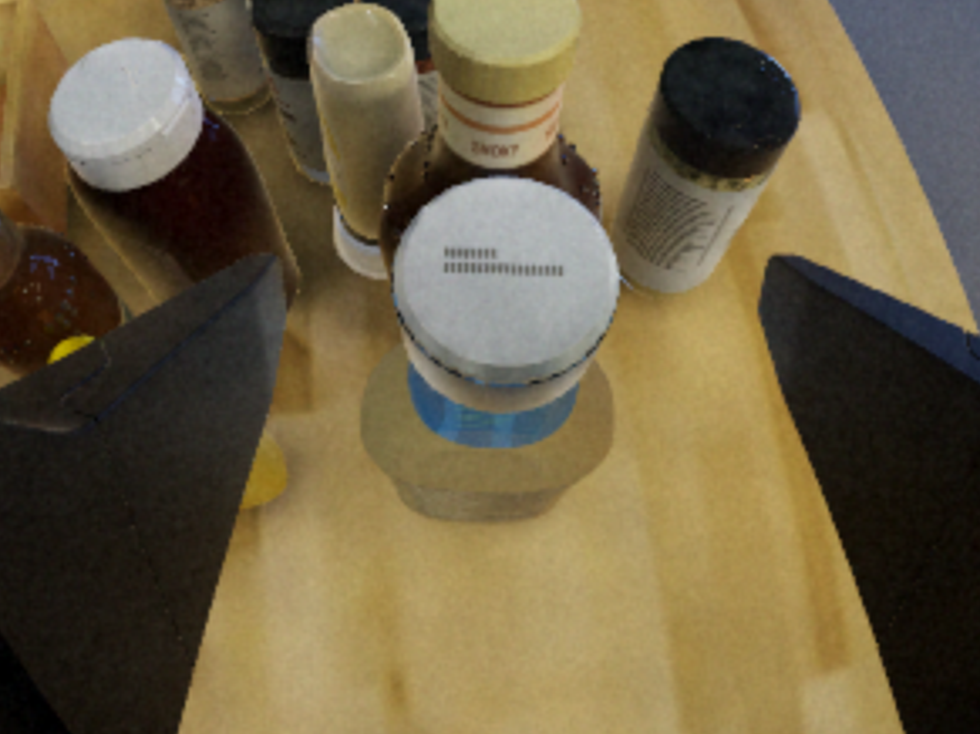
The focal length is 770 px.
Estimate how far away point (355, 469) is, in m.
0.327
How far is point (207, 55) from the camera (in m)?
0.369
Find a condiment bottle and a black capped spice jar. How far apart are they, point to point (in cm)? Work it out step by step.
Condiment bottle: pixel (506, 469), depth ≈ 19.8 cm
Black capped spice jar: pixel (692, 227), depth ≈ 29.6 cm
Difference across the image ≈ 10.7 cm
Depth difference = 29.6 - 19.8 = 9.8 cm
Total distance = sqrt(difference across the image^2 + depth difference^2) = sqrt(10.7^2 + 9.8^2) = 14.5 cm
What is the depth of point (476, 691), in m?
0.282
